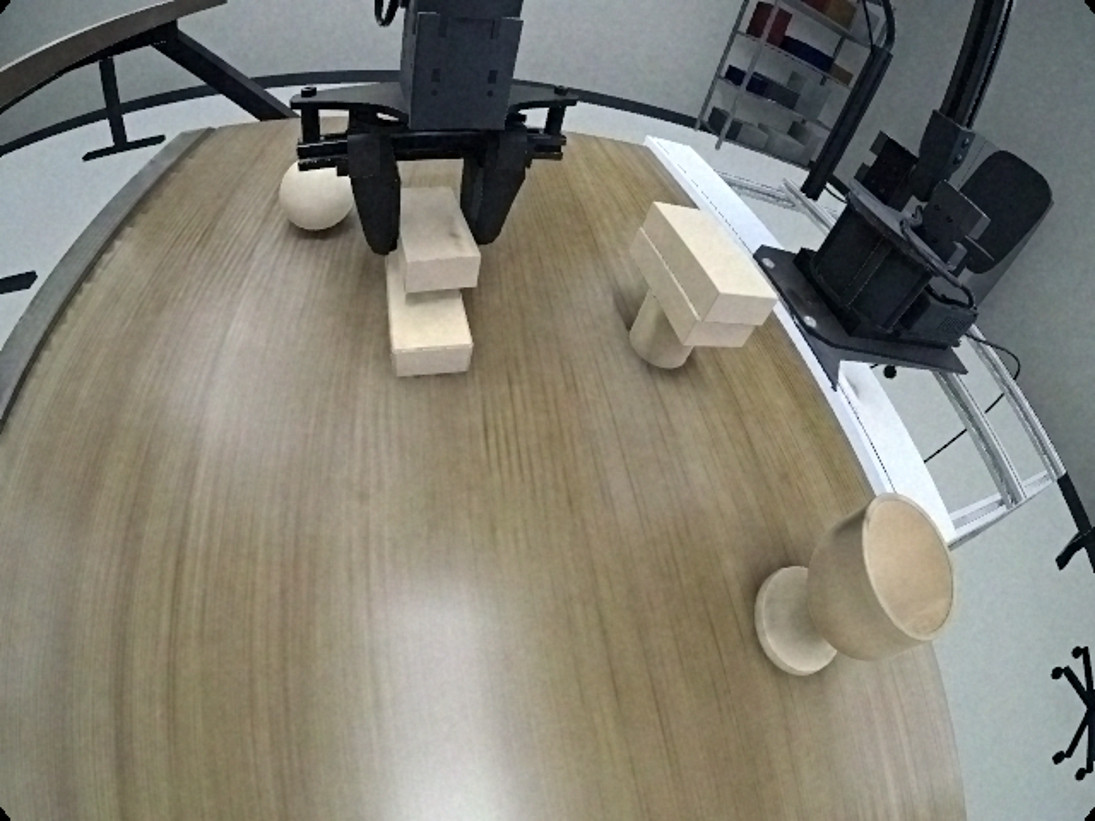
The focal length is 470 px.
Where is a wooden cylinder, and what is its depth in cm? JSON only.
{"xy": [651, 322], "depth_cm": 19.1}
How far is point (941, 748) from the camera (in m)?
0.110
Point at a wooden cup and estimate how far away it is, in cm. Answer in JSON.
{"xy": [846, 606], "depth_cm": 9.8}
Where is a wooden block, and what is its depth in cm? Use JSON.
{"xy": [435, 265], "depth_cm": 16.0}
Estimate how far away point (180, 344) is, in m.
0.155
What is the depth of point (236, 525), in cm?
12.1
